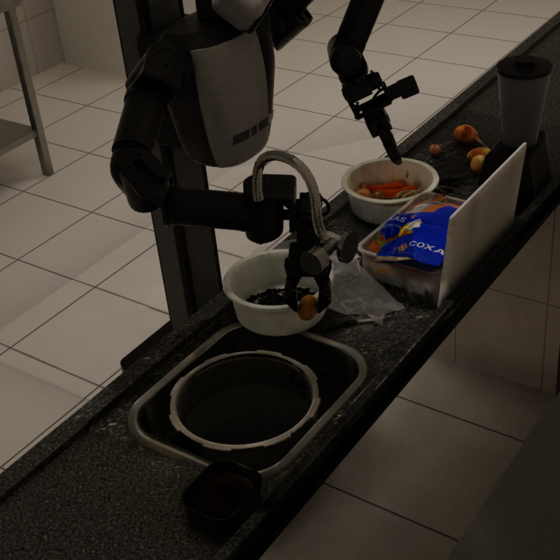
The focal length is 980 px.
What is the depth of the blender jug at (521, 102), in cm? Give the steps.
Real span: about 11.1 cm
Endpoints: (499, 102), (544, 102)
Span in pixels = 544 - 499 = 45 px
Distance from the camera = focal length * real span / span in pixels = 980 * 11.1 / 45 = 241.7 cm
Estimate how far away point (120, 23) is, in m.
2.333
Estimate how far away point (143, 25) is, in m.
2.297
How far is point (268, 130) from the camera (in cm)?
241.1
